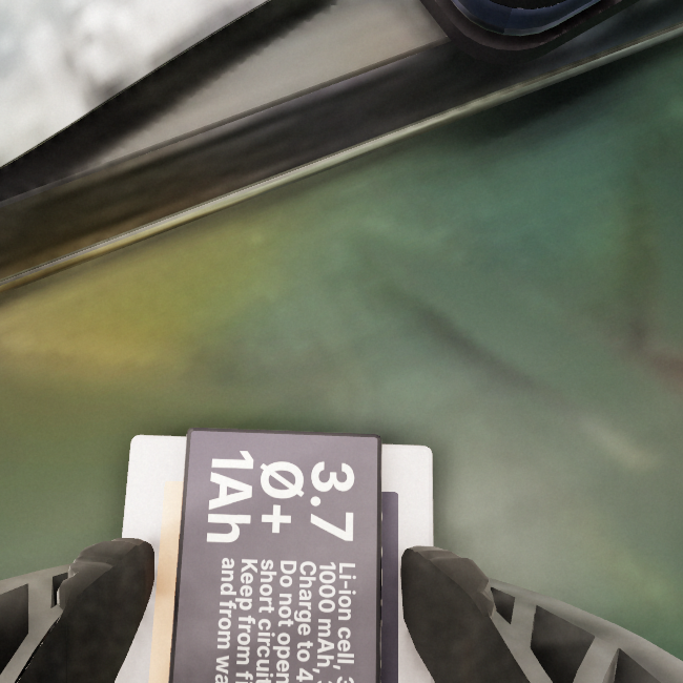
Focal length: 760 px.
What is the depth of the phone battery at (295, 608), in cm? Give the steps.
Actual size ≈ 3.2 cm
Opposite edges: (174, 604), (381, 612)
Size in pixels = √((381 - 174)² + (612 - 604)²) = 207 px
Distance from the camera = focal length · actual size / size in pixels = 760 · 3.2 / 207 = 11.7 cm
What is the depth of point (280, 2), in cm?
13.2
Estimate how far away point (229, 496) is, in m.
0.122
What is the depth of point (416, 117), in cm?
15.1
